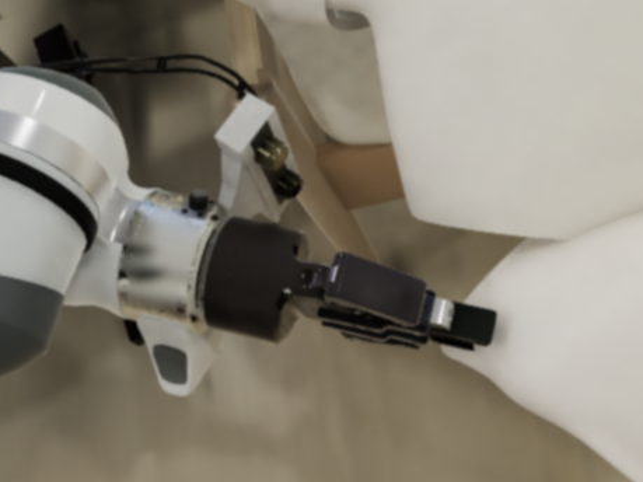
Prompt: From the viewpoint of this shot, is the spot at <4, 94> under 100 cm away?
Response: Yes.

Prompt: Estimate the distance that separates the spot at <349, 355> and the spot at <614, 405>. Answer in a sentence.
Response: Between the spot at <349, 355> and the spot at <614, 405>, the distance is 79.5 cm.

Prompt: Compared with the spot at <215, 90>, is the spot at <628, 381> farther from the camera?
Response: No.

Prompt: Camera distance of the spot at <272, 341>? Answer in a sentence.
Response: The spot at <272, 341> sits 56.3 cm from the camera.

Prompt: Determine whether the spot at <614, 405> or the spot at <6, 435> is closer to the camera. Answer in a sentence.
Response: Of the spot at <614, 405> and the spot at <6, 435>, nearest the camera position is the spot at <614, 405>.

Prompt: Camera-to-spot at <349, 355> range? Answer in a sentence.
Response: The estimated depth of the spot at <349, 355> from the camera is 128.4 cm.

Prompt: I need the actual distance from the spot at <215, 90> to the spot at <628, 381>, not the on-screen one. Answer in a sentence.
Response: The estimated distance from the spot at <628, 381> to the spot at <215, 90> is 113.7 cm.

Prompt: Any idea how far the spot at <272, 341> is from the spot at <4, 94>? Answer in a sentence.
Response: The spot at <272, 341> and the spot at <4, 94> are 21.1 cm apart.

